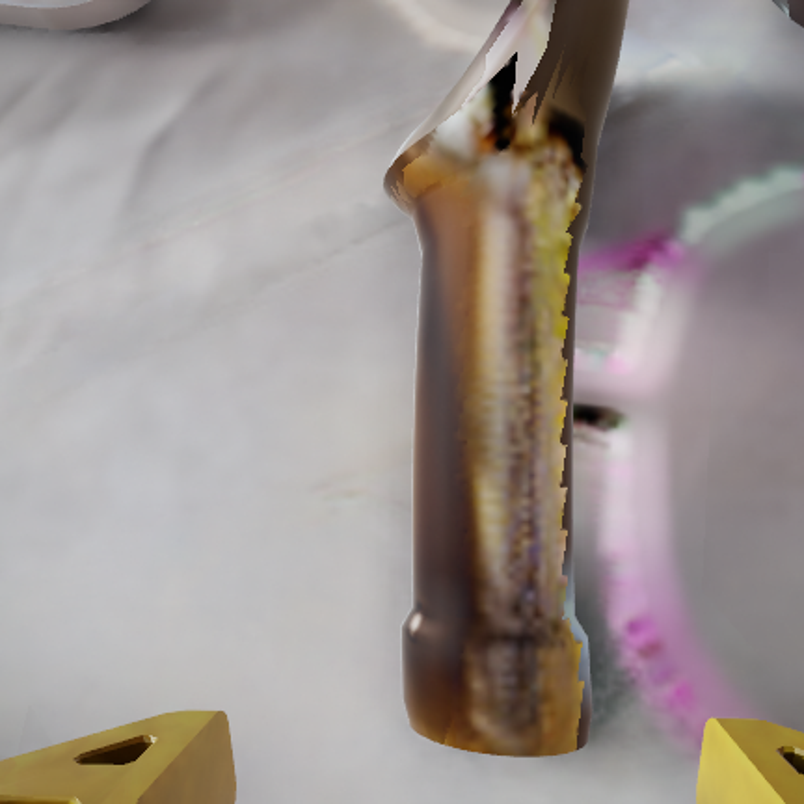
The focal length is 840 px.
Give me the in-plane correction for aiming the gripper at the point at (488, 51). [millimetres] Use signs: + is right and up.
[3, 70]

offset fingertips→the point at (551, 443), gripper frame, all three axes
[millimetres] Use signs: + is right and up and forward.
[13, 16, 43]

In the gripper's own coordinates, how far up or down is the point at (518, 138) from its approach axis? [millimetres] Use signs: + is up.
58

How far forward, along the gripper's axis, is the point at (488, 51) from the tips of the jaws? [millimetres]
53

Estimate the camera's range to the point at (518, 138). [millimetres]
120

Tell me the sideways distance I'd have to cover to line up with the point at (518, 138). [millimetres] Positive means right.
7

